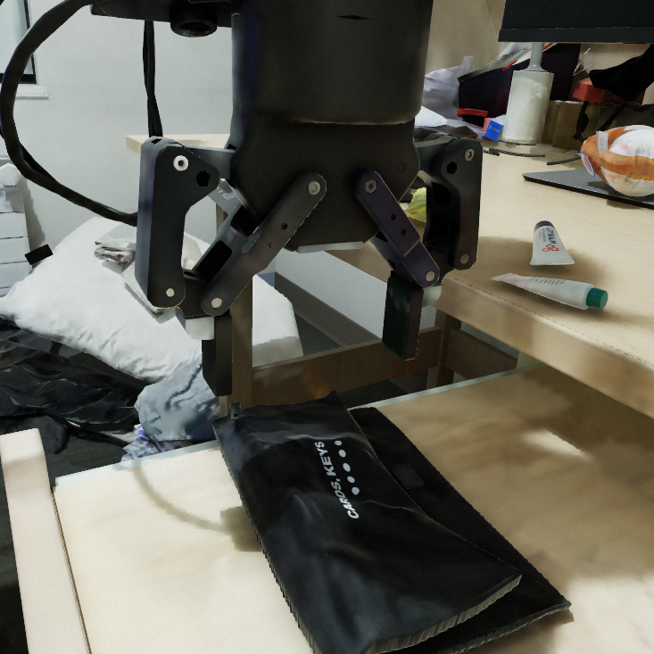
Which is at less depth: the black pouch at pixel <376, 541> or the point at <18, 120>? the black pouch at pixel <376, 541>
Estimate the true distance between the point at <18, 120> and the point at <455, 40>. approx. 1.30 metres
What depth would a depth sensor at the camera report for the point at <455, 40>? approx. 1.25 metres
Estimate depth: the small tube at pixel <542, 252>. approx. 0.44 metres
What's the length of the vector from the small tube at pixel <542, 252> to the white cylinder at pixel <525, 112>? approx. 0.66 metres
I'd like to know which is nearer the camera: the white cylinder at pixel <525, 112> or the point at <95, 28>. the white cylinder at pixel <525, 112>
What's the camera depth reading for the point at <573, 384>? approx. 0.44 metres
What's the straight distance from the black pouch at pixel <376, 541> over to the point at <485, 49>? approx. 1.29 metres
